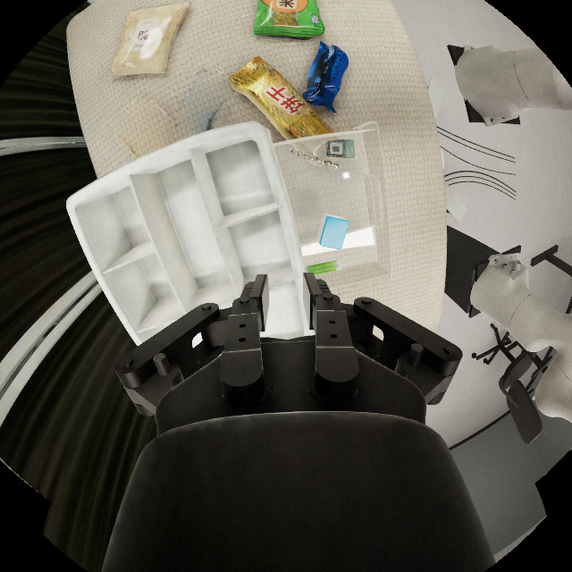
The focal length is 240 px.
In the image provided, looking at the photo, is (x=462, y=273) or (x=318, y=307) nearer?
(x=318, y=307)

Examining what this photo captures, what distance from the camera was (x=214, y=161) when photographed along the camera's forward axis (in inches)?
6.37

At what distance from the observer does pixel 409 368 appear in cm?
7.7

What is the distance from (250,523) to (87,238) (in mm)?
193

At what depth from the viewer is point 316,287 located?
132 mm

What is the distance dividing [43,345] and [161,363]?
1.852 feet

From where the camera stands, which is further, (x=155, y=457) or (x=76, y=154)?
(x=76, y=154)

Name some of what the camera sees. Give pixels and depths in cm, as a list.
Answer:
- teal box (341, 148): 24.9 cm
- blue snack pack (325, 83): 24.4 cm
- beige snack bag (147, 60): 20.5 cm
- green cylinder (317, 269): 33.5 cm

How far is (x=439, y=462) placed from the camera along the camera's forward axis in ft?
0.08

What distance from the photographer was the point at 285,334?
0.815 ft

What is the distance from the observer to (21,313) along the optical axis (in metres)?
0.29

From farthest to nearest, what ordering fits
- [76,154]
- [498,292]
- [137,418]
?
[76,154]
[137,418]
[498,292]

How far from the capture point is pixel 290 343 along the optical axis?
0.09m

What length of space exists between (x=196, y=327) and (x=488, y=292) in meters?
0.63

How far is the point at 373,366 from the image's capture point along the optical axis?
7.2cm

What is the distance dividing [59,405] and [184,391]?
54.5 centimetres

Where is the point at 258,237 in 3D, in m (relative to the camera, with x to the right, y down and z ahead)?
(-0.023, -0.040, 0.196)

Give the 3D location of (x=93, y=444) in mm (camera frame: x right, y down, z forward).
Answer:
(-403, 332, 306)
